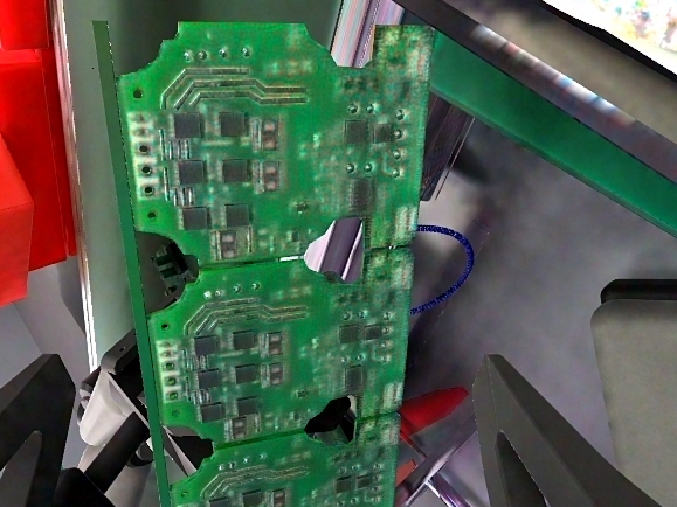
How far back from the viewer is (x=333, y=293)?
5.87 inches

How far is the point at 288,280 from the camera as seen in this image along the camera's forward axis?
0.468ft

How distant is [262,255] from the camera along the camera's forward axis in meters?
0.137

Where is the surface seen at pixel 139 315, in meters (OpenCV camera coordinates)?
(-0.053, 0.017, 0.131)

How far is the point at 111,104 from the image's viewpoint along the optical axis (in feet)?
0.366

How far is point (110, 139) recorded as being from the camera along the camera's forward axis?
0.374 feet

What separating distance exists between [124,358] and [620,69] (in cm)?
22.6

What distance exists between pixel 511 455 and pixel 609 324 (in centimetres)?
82.6

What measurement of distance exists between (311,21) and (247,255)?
220 mm

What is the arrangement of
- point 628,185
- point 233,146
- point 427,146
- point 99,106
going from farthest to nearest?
1. point 99,106
2. point 427,146
3. point 628,185
4. point 233,146

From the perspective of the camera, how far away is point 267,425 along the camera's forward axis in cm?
15.8

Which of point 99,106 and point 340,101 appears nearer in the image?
point 340,101

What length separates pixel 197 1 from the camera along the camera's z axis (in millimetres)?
377

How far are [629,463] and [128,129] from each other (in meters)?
0.999

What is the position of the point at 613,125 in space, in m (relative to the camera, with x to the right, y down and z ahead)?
(0.083, -0.039, 0.159)

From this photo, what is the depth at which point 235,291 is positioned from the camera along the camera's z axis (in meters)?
0.137

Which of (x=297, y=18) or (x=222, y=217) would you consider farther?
(x=297, y=18)

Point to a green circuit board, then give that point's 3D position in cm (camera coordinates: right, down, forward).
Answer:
[284,111], at (-1.4, -3.6, 12.5)
